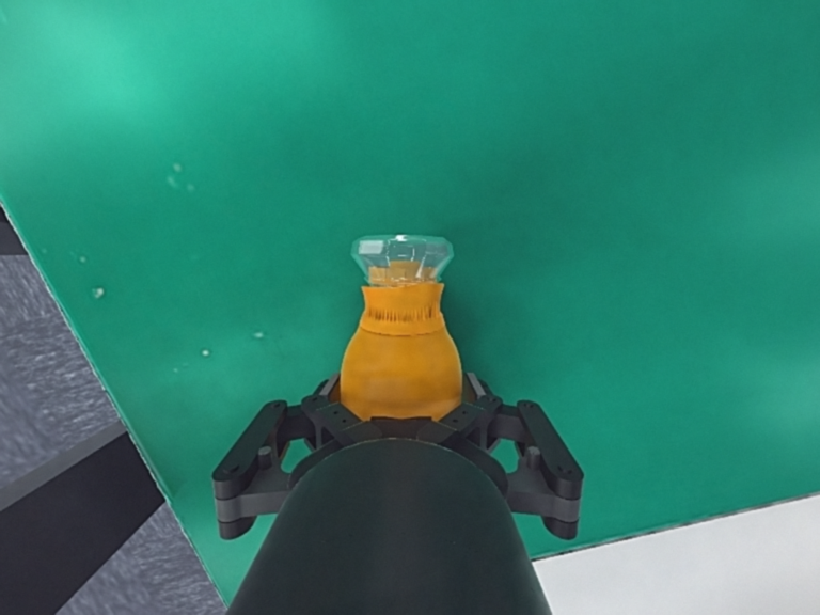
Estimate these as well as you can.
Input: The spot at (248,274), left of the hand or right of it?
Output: left
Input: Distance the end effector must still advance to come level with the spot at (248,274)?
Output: 1.7 cm
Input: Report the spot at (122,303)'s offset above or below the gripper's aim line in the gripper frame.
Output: 5.6 cm up
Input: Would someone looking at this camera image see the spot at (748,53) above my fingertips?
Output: yes
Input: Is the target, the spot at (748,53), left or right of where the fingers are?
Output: right
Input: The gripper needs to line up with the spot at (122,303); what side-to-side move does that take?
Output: 22.0 cm left
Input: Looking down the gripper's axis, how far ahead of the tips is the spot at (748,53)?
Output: 1.0 cm
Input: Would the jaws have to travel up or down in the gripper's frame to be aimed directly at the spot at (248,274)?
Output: up
